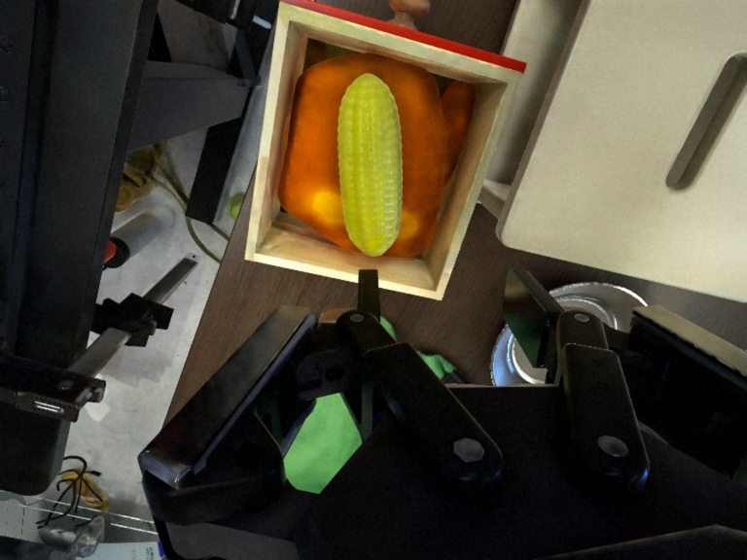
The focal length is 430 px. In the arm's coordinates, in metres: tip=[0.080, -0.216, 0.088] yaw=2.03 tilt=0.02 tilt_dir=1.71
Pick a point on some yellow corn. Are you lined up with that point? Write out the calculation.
Yellow corn: pixel (372, 188)
Where the gripper would land: (413, 220)
Gap right in the image ≈ -0.026 m
Gap up in the image ≈ 0.026 m
Image right, in the arm's axes = (cos(yaw), sin(yaw)) = (cos(2.03), sin(2.03)) = (-0.443, 0.896)
Image up, in the arm's axes = (-sin(yaw), cos(yaw)) = (-0.896, -0.443)
Move = gap right · image right + gap up · image up = -0.026 · (-0.443, 0.896) + 0.026 · (-0.896, -0.443) = (-0.012, -0.035) m
New position = tip + move = (0.080, -0.216) + (-0.012, -0.035) = (0.068, -0.251) m
Distance to move = √((-0.012)² + (-0.035)²) = 0.037 m
Lined up (within 0.02 m)? 0.037 ≥ 0.02, so no
